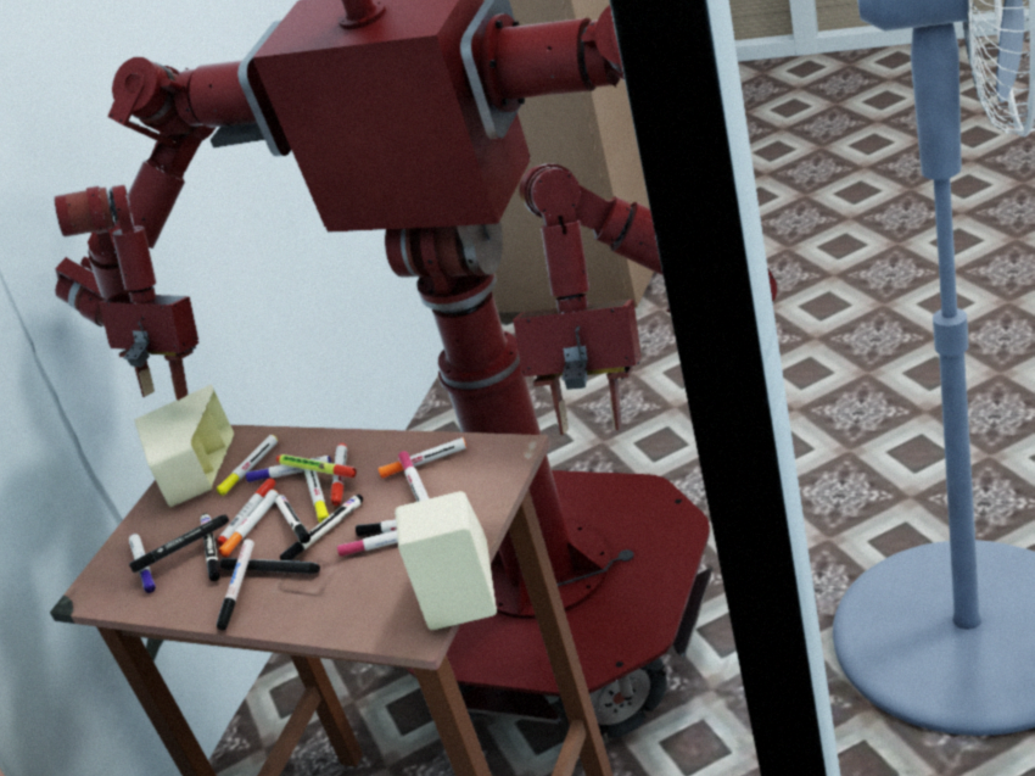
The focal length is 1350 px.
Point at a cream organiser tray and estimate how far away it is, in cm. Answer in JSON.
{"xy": [458, 591], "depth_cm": 162.0}
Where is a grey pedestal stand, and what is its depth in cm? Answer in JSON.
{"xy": [951, 607], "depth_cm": 240.9}
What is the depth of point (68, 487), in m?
2.294
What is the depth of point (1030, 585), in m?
2.405
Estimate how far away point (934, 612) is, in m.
2.412
